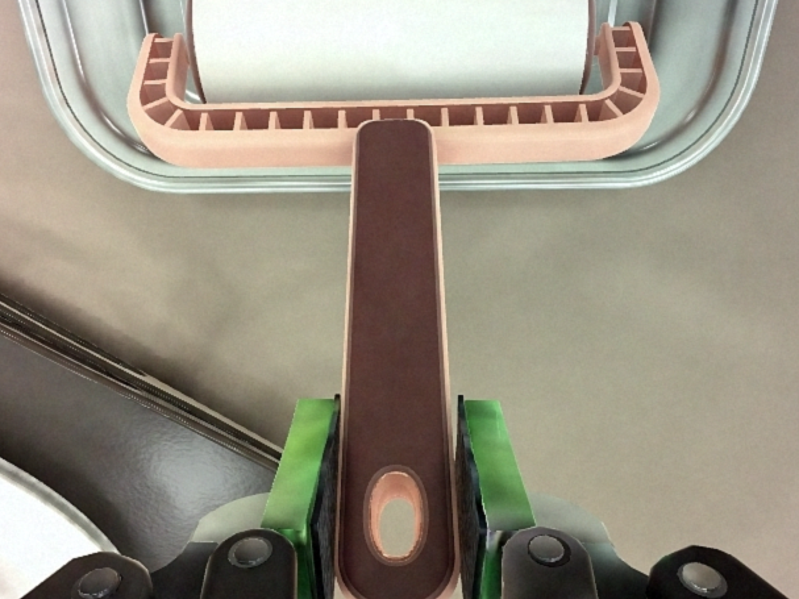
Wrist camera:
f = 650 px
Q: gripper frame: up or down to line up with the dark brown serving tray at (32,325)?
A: down
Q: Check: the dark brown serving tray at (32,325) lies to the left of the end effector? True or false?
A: true
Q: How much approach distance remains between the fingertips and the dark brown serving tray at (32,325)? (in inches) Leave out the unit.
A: 3.7
